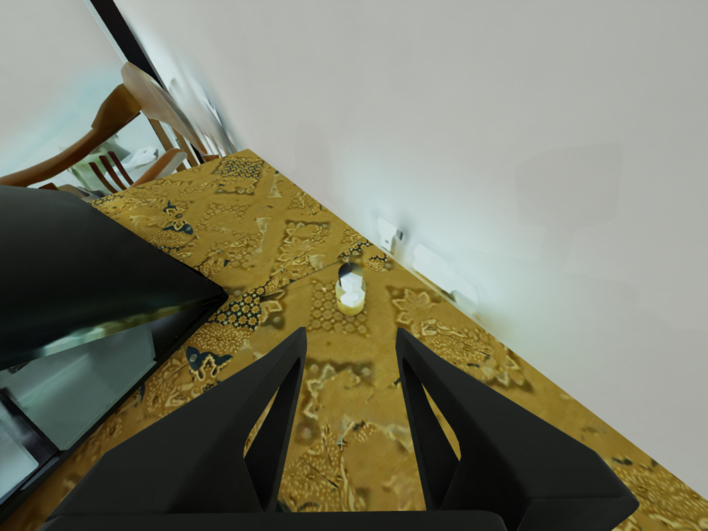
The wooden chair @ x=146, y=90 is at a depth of 49.5 cm.
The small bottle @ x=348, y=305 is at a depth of 21.9 cm.
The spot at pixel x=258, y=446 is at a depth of 7.7 cm.
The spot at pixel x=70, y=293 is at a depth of 16.9 cm.
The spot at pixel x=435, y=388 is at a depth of 6.5 cm.
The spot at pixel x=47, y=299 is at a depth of 15.8 cm.
